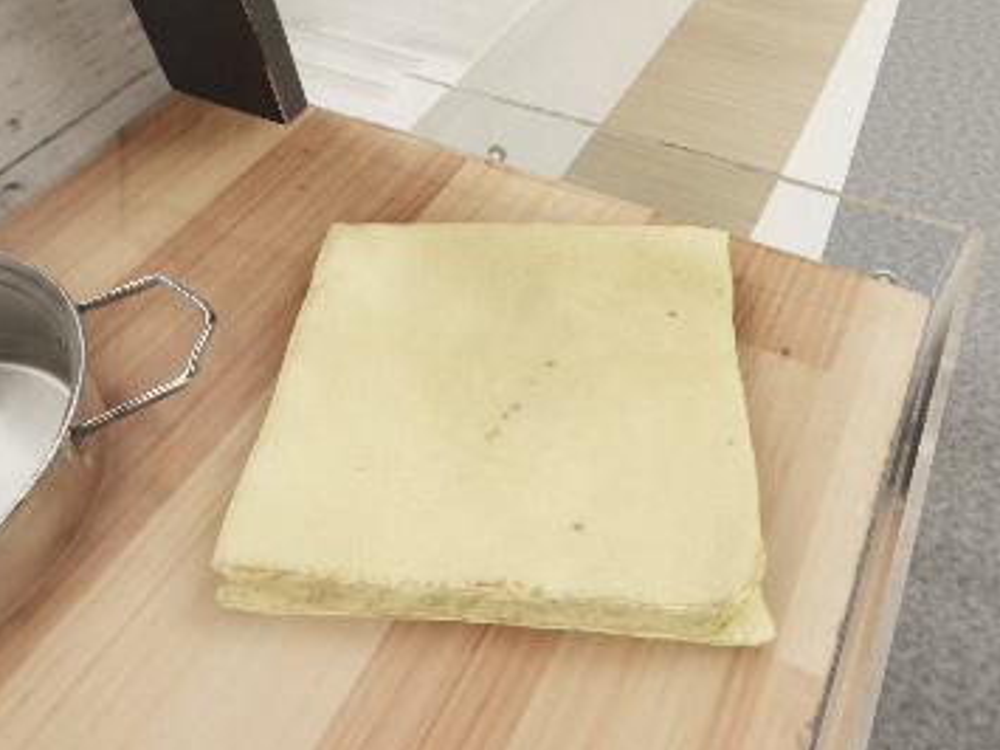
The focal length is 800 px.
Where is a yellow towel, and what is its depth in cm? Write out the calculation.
Pixel: (485, 367)
Edge pixels: (262, 426), (748, 436)
Span in pixels = √((748 - 262)² + (436 - 426)²) = 486 px
Actual span ≈ 10.2 cm
Depth = focal length × actual span / span in pixels = 800 × 10.2 / 486 = 16.8 cm
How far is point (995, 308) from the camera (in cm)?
97.7
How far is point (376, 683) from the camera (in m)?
0.146
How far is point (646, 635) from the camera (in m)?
0.149
